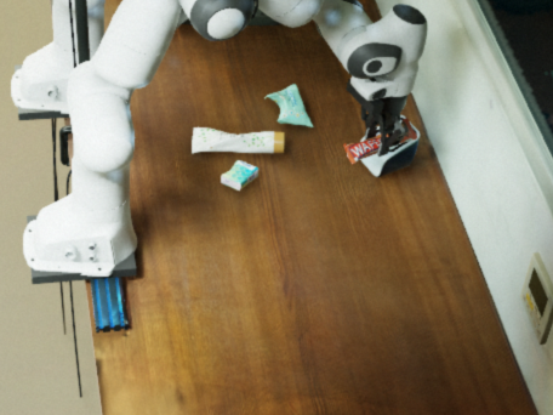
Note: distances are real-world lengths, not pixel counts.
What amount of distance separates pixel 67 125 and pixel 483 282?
0.983 meters

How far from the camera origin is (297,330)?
8.828 ft

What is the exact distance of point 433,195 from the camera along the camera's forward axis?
299.8 cm

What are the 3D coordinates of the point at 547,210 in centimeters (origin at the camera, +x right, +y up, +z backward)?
(48.8, -0.6, -246.8)

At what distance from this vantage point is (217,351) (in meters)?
2.638

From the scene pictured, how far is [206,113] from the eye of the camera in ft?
10.290

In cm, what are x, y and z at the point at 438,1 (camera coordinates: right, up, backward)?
(35.5, 45.1, -300.0)

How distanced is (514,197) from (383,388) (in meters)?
0.443

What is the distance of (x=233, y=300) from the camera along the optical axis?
273.5cm

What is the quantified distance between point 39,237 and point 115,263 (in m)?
0.157

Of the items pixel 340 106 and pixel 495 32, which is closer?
pixel 495 32

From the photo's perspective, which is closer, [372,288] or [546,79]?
[546,79]

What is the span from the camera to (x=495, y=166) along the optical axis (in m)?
2.720

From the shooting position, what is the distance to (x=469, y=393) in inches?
102.80

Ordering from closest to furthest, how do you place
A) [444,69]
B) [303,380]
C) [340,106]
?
1. [303,380]
2. [444,69]
3. [340,106]

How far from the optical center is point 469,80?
9.294 feet

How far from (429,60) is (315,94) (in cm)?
29.1
